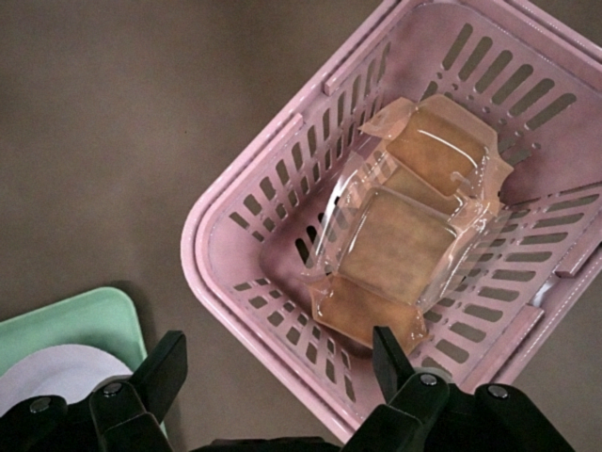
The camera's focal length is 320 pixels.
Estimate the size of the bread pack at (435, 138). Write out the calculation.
Physical span ≈ 12.2 cm
Edges: (389, 103), (500, 187)
Span in pixels = √((500 - 389)² + (187 - 103)²) = 139 px
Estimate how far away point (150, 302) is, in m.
0.345
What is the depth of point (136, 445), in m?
0.074
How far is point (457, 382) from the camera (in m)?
0.186
